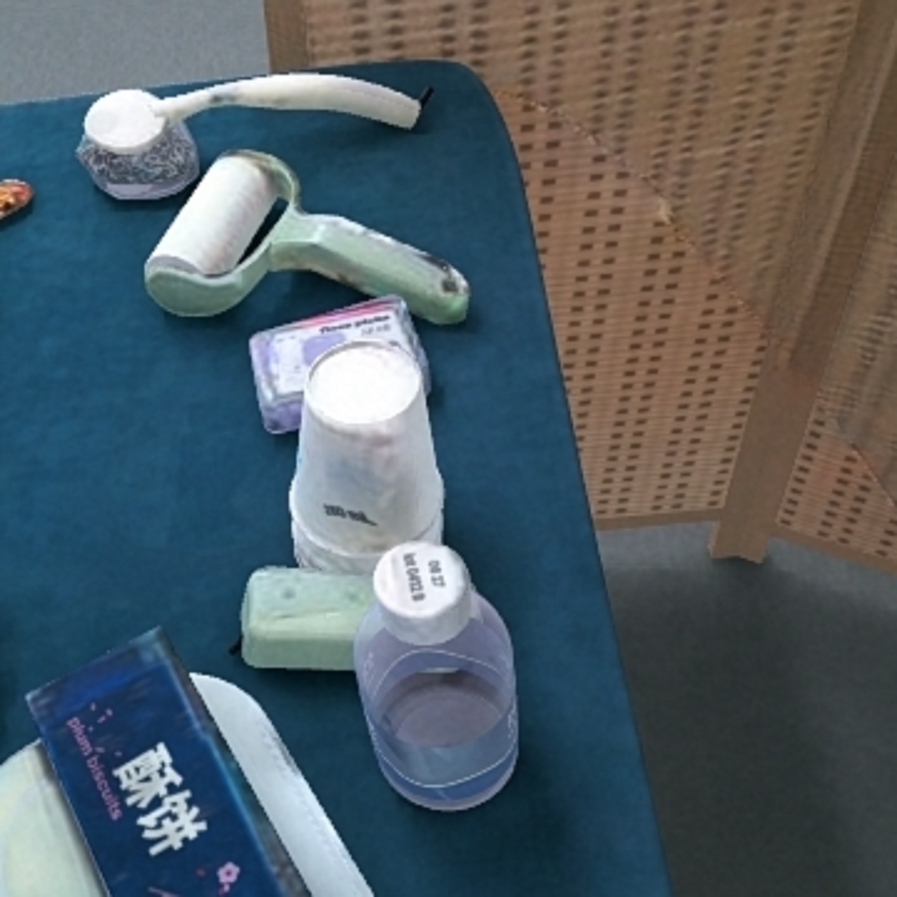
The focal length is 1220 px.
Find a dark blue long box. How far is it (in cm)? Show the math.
Position in the image: (135, 773)
Edge pixels: (85, 839), (236, 759)
Apparent span = √((236 - 85)² + (839 - 759)²) = 171 px
Physical span ≈ 5.6 cm
Distance from the camera = focal length · physical span / apparent span = 1220 · 5.6 / 171 = 40.0 cm
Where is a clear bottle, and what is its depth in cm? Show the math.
Position in the image: (452, 746)
Edge pixels: (364, 710), (515, 695)
Apparent span = √((515 - 364)² + (710 - 695)²) = 152 px
Physical span ≈ 5.8 cm
Distance from the camera = focal length · physical span / apparent span = 1220 · 5.8 / 152 = 46.6 cm
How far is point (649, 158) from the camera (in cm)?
101.2
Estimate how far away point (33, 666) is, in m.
0.575
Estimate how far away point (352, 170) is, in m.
0.793
